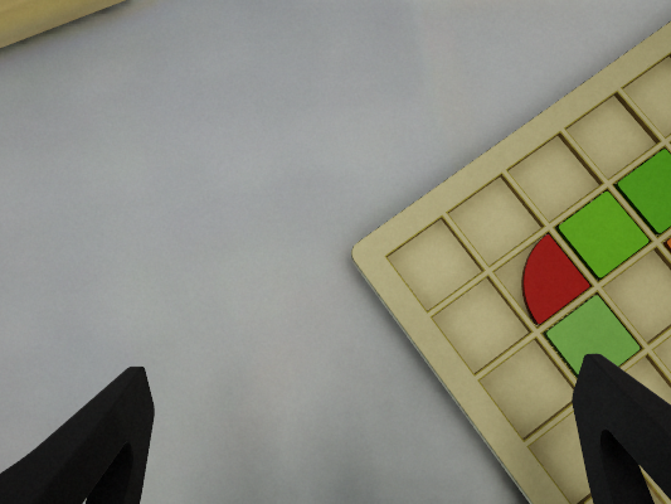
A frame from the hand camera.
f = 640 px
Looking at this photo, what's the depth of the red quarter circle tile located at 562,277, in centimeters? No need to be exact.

24 cm.

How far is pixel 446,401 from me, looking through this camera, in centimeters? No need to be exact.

24 cm.

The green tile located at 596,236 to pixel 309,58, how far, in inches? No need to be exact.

5 in.

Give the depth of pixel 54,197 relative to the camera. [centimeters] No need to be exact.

26 cm.

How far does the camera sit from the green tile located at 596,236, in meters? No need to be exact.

0.24 m.

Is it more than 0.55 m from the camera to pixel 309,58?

Nope.

